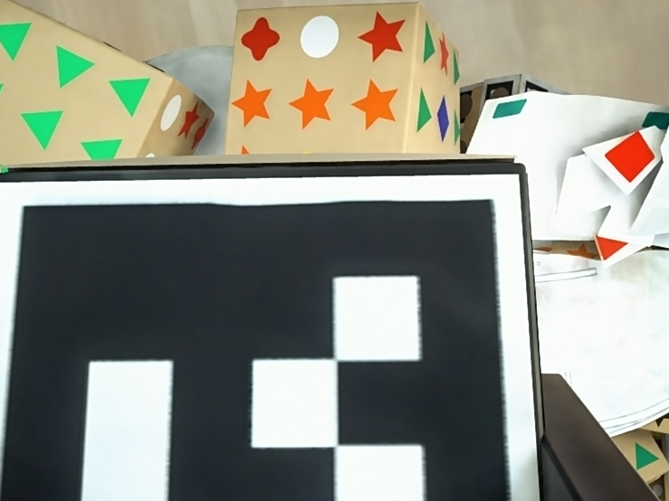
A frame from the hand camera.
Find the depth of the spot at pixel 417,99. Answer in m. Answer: 0.199 m
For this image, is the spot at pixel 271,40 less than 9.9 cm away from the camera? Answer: no
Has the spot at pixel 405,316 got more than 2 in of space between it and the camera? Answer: yes
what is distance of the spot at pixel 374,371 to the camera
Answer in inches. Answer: 2.8 in
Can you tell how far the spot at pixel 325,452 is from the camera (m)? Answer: 0.071 m
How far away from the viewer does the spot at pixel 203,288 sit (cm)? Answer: 7.5 cm
